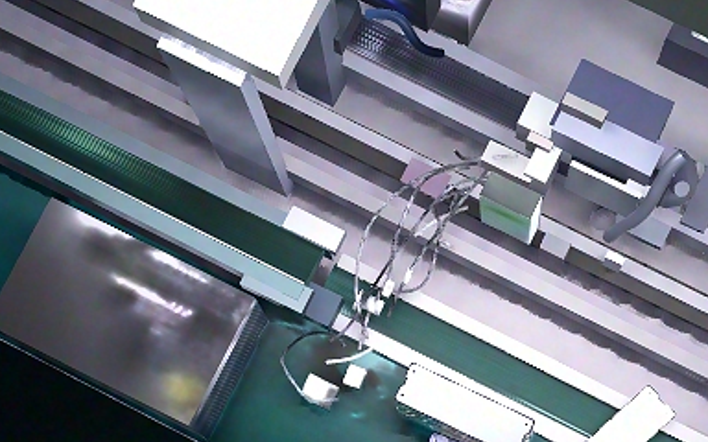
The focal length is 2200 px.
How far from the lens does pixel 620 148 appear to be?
251.2cm

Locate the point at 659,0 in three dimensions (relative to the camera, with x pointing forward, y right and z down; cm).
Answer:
(139.1, 19.3, -14.0)

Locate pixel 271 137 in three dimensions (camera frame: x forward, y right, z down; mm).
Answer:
(2584, -96, -98)

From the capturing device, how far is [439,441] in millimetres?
2710

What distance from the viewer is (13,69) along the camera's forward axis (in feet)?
9.955

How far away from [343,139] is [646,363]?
1.652 ft

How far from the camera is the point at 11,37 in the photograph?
2.914m

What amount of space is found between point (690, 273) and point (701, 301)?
157 mm

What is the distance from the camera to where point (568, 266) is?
2952mm

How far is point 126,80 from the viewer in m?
2.865

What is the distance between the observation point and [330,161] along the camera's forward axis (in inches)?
117.79

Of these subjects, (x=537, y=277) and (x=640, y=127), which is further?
(x=537, y=277)

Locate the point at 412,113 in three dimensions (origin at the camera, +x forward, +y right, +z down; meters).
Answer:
(2.999, 0.079, -0.147)

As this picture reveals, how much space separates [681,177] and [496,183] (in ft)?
0.822

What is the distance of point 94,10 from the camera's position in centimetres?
289.9

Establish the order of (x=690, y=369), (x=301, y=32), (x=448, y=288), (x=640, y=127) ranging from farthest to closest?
(x=448, y=288) > (x=690, y=369) > (x=640, y=127) > (x=301, y=32)

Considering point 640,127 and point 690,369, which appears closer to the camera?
point 640,127

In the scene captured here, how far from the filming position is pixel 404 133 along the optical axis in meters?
2.994

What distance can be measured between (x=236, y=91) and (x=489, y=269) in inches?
25.87

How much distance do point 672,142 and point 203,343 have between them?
0.758m

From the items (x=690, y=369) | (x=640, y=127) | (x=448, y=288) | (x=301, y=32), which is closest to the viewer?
(x=301, y=32)

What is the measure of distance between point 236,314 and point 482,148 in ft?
1.755

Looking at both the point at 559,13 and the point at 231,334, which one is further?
the point at 559,13
